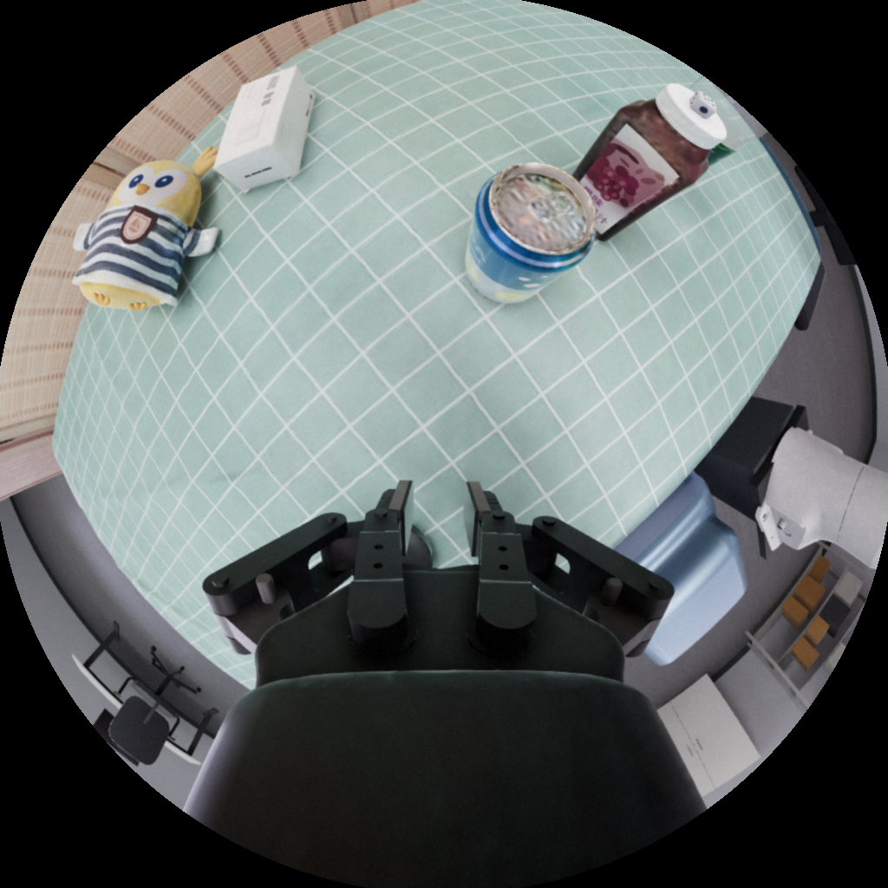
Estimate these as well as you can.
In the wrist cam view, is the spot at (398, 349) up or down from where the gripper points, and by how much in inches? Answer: 3.2 inches up.
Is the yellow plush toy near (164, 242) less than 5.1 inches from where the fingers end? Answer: Nope.
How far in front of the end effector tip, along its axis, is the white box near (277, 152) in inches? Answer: 2.4 inches.
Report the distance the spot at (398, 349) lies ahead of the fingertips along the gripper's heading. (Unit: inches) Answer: 4.2 inches.
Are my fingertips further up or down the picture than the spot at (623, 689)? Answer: Up.
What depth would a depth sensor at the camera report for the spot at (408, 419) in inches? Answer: 9.8 inches.
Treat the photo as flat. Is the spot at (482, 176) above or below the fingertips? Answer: Above.
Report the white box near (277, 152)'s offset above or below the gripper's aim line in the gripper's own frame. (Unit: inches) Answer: 10.3 inches up.
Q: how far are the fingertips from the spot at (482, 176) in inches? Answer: 10.4 inches.
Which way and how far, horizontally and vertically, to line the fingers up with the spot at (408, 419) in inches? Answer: 0.9 inches left; 1.0 inches up.
